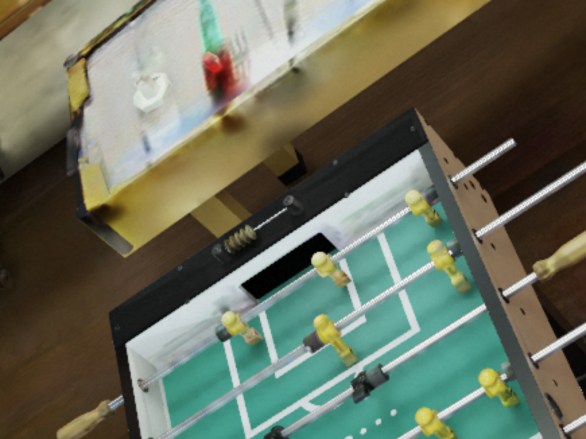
(1) If I'm looking through this camera, how far away is point (x=315, y=175)? Answer in a sentence.
Solution: Point (x=315, y=175) appears at a camera distance of 9.2 ft.
(2) Depth reading at the rod seen at (x=321, y=338)? Answer in a sentence.
Solution: Relative to the camera, the rod seen at (x=321, y=338) sits at a depth of 8.5 ft.
(3) Please tell me the depth of point (x=108, y=169) as seen from the camera. Answer in a sentence.
Solution: The z-distance from the camera to point (x=108, y=169) is 11.1 ft.
